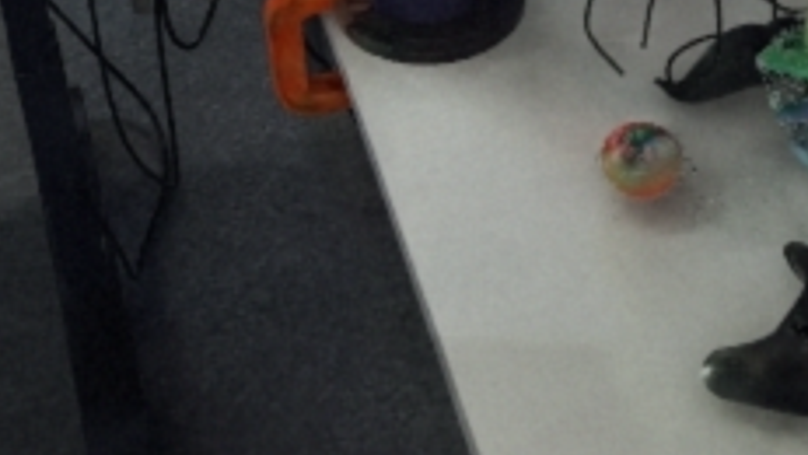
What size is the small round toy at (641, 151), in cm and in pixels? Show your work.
True size ~ 5.8 cm
Endpoints: (641, 122), (641, 198)
Size in pixels = 198 - 122 = 76 px
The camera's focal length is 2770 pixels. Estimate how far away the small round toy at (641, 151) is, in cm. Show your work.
Distance = focal length * true size / size in pixels = 2770 * 5.8 / 76 = 211.4 cm
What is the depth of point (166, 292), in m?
3.08
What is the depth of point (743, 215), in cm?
206.8
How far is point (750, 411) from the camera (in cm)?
193.8
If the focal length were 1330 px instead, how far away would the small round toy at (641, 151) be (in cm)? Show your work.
Distance = focal length * true size / size in pixels = 1330 * 5.8 / 76 = 101.5 cm
